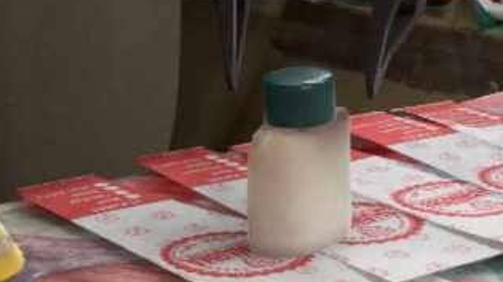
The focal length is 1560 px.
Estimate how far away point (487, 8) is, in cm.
136.2
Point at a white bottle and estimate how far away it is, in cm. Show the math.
Position in the image: (297, 199)
Edges: (298, 129), (298, 256)
Size in pixels = 256 - 129 = 127 px
Real size ≈ 6.4 cm
Depth = focal length · real size / size in pixels = 1560 · 6.4 / 127 = 78.6 cm
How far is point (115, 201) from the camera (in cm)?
87.1
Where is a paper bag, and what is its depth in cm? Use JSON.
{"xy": [382, 230], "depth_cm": 81.4}
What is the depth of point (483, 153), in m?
0.948
